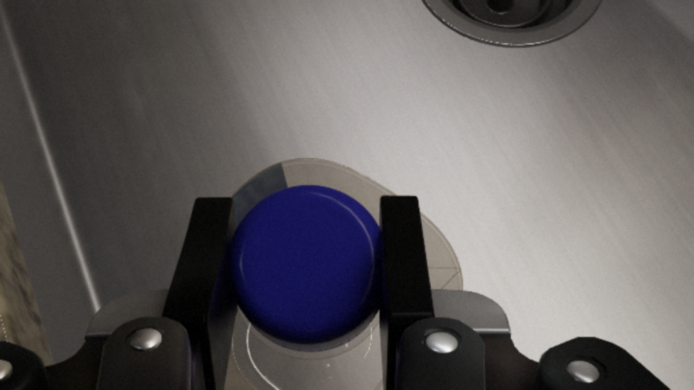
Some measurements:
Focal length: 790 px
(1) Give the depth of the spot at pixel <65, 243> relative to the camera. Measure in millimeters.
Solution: 393
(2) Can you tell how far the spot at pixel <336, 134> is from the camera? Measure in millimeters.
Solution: 424
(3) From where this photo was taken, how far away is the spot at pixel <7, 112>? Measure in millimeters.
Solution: 390
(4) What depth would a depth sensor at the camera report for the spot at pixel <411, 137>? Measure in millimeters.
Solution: 423
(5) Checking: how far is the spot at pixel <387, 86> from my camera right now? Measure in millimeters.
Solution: 438
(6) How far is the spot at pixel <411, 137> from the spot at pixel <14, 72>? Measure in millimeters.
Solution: 223
